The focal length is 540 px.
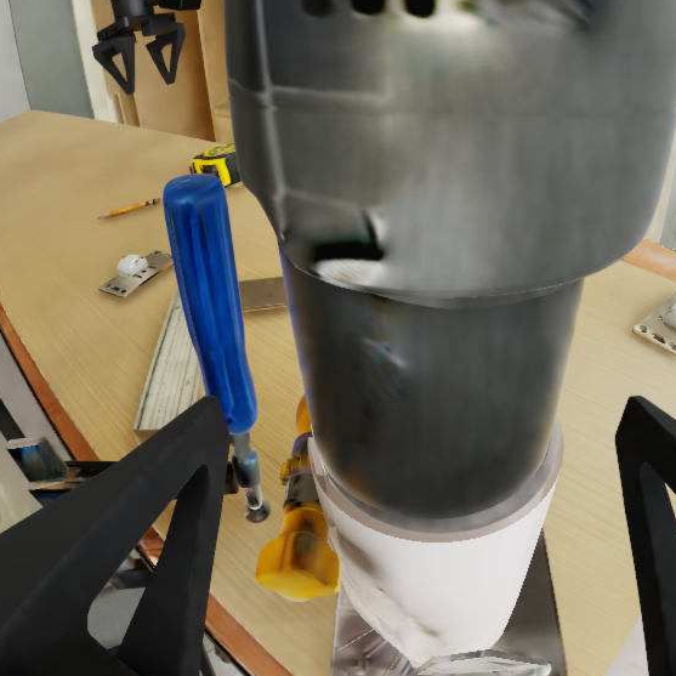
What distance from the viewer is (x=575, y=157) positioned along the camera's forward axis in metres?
0.058

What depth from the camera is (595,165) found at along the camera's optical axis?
0.193 ft

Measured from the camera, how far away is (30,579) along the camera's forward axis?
0.055m

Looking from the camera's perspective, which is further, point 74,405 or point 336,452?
point 74,405

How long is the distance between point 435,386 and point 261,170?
45 mm

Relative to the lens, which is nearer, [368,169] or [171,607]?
[368,169]

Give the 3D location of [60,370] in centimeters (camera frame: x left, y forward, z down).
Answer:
(20.6, 36.1, 2.3)

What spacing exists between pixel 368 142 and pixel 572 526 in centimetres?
22.4

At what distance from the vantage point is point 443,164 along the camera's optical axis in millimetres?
60

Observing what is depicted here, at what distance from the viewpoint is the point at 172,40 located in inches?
26.20

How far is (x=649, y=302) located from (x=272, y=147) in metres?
0.375

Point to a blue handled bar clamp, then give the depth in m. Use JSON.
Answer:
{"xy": [191, 251], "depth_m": 0.168}

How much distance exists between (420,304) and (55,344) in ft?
1.283

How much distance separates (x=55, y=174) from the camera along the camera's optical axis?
783 mm

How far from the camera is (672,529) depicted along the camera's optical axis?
0.289 feet

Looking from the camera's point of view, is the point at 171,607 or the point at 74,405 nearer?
the point at 171,607

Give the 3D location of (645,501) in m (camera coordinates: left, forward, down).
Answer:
(-0.061, 0.092, 0.034)

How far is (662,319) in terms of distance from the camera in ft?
1.086
